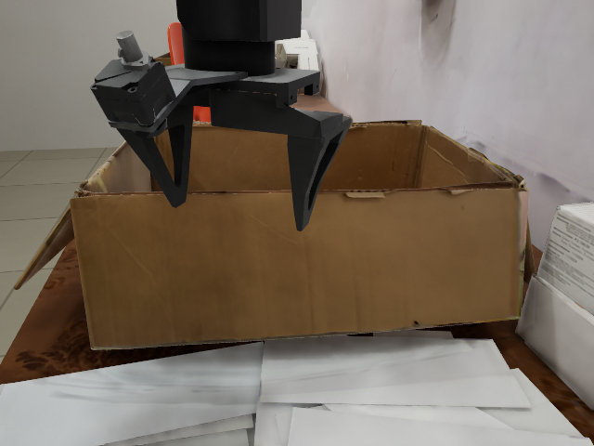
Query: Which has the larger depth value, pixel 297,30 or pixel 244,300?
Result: Pixel 244,300.
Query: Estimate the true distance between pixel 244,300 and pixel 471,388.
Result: Approx. 24.4 centimetres.
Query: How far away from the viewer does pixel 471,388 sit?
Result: Approx. 43.7 centimetres.
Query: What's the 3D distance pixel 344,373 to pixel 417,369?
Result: Approx. 7.7 centimetres.
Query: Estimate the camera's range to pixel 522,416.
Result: Approx. 41.2 centimetres.
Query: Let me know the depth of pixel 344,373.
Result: Approx. 45.2 centimetres.
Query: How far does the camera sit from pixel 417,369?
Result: Approx. 45.9 centimetres.
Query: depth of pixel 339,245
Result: Approx. 45.1 centimetres.
